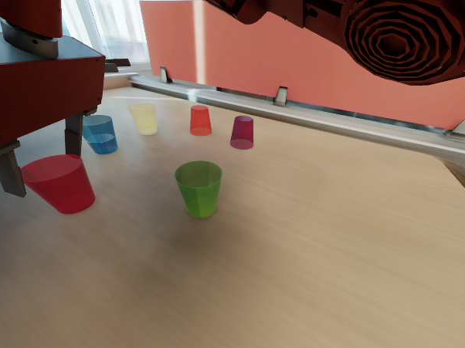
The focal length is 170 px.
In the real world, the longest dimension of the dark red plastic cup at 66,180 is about 10 centimetres.
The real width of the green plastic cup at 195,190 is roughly 6 centimetres.
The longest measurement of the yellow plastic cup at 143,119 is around 10 centimetres.
